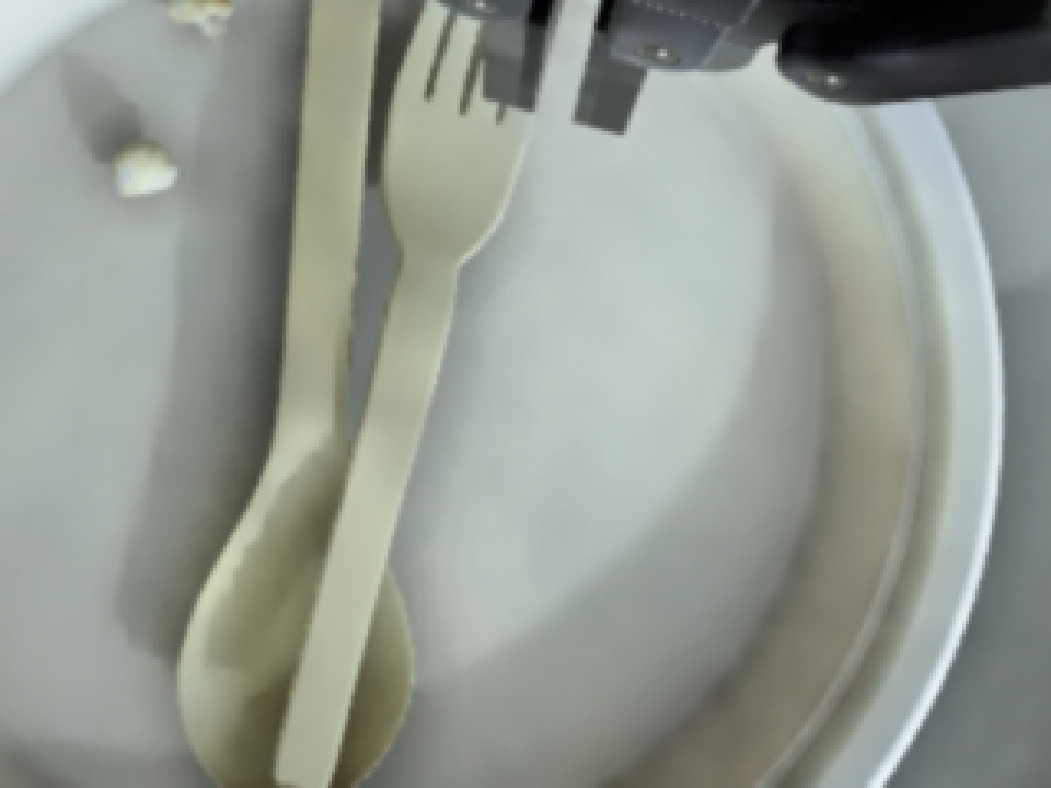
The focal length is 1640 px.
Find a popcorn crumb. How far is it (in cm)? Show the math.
Pixel: (159, 169)
Opposite edges: (114, 182), (170, 154)
Apparent span = sqrt((170 - 114)**2 + (182 - 154)**2) = 63 px
True span ~ 1.0 cm
Depth = focal length * true span / apparent span = 1640 * 1.0 / 63 = 26.0 cm
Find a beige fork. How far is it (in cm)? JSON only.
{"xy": [425, 165], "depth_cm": 28.9}
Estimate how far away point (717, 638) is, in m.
0.290
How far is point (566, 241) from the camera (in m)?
0.298
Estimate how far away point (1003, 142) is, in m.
0.316
